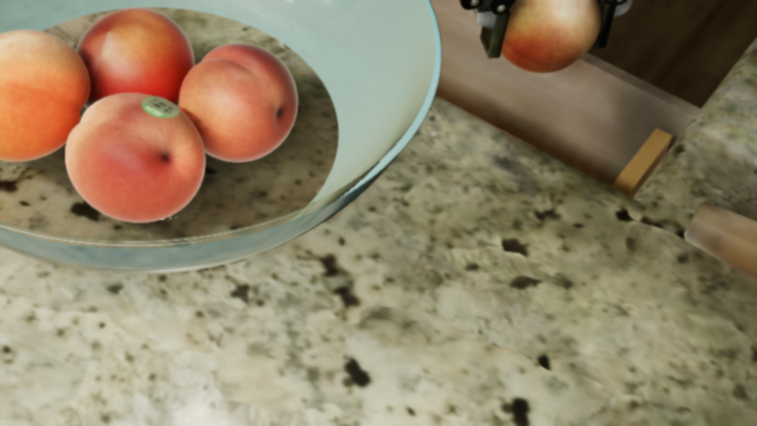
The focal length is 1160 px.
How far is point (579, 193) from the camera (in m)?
0.669
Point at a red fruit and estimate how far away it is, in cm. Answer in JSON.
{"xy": [134, 140], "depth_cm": 56.1}
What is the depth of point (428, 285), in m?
0.611
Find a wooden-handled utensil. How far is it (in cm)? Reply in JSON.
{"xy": [712, 231], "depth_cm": 60.1}
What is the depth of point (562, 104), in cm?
88.6
